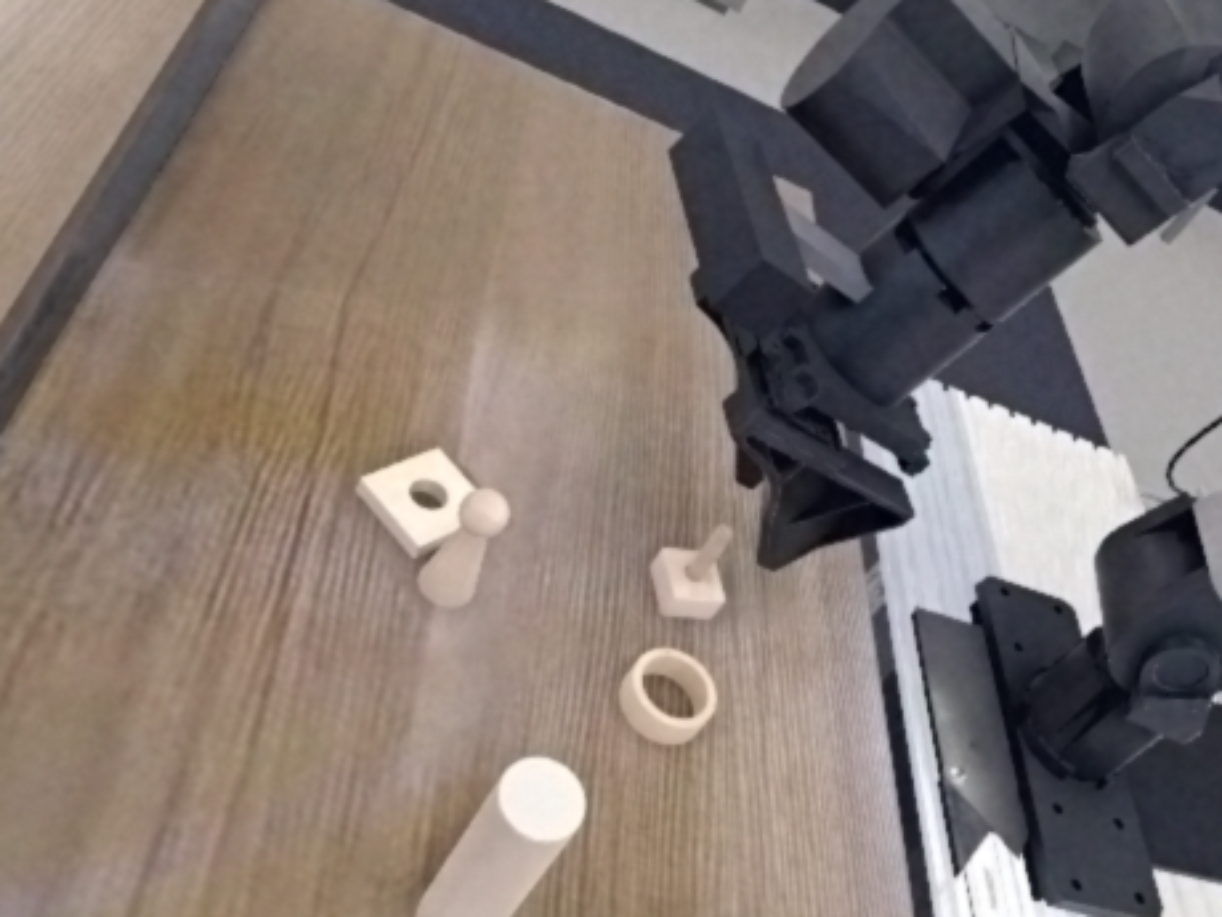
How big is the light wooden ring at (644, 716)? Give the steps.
True span ≈ 4.2 cm
Opposite edges: (635, 729), (699, 664)
Span in pixels = sqrt((699 - 635)^2 + (729 - 664)^2) = 91 px
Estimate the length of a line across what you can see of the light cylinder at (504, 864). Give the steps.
True span ≈ 2.8 cm
Opposite edges: (465, 834), (533, 886)
Span in pixels = sqrt((533 - 465)^2 + (886 - 834)^2) = 86 px
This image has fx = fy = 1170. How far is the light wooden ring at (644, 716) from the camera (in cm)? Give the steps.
Distance from the camera = focal length * true span / span in pixels = 1170 * 4.2 / 91 = 54.0 cm
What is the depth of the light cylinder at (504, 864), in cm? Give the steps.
Distance from the camera = focal length * true span / span in pixels = 1170 * 2.8 / 86 = 38.1 cm
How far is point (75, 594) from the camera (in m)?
0.43
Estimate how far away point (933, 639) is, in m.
0.65
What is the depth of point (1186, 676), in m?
0.54
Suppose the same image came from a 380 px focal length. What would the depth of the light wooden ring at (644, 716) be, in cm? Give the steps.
Distance from the camera = focal length * true span / span in pixels = 380 * 4.2 / 91 = 17.5 cm
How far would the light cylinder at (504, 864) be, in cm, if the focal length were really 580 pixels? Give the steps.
Distance from the camera = focal length * true span / span in pixels = 580 * 2.8 / 86 = 18.9 cm
